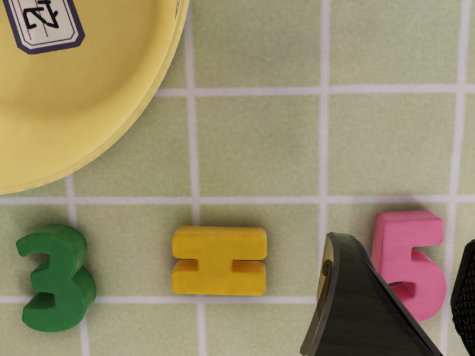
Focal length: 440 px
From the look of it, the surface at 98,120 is 0.148 m from the camera.
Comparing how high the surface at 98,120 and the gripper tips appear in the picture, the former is higher.
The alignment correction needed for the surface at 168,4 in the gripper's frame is 0.063 m to the left and 0.059 m up.
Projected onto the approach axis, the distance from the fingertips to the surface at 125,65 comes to 0.064 m.
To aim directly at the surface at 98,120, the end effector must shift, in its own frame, up.
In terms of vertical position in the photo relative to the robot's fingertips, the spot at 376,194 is further up.
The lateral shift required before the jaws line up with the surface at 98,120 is 0.087 m to the left.
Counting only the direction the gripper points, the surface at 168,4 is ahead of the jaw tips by 0.059 m.
